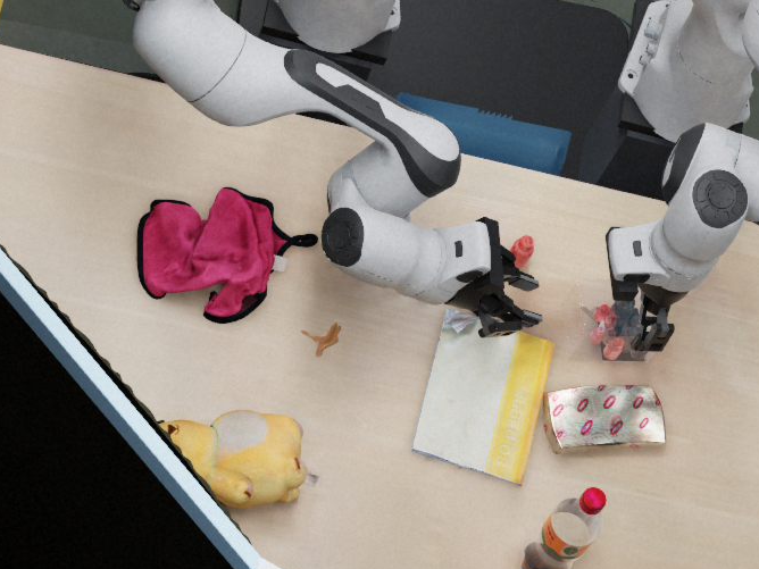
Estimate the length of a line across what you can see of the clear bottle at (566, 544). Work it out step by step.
Actual span ≈ 6.0 cm
Endpoints: (542, 525), (581, 556)
Apparent span = √((581 − 542)² + (556 − 525)²) = 50 px
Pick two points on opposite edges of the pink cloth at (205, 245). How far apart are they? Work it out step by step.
Actual span ≈ 18.7 cm
Endpoints: (150, 204), (266, 290)
Apparent span = √((266 − 150)² + (290 − 204)²) = 144 px
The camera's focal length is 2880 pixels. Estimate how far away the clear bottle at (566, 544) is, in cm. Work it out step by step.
Distance = focal length × actual span ÷ apparent span = 2880 × 6.0 ÷ 50 = 345.6 cm
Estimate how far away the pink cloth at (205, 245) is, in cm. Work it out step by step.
Distance = focal length × actual span ÷ apparent span = 2880 × 18.7 ÷ 144 = 374.0 cm
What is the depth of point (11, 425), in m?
2.62
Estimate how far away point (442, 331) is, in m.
3.70
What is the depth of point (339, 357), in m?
3.66
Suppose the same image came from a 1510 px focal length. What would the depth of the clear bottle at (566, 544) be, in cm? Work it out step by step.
Distance = focal length × actual span ÷ apparent span = 1510 × 6.0 ÷ 50 = 181.2 cm
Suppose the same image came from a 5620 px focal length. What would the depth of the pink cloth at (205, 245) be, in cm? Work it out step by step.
Distance = focal length × actual span ÷ apparent span = 5620 × 18.7 ÷ 144 = 729.8 cm
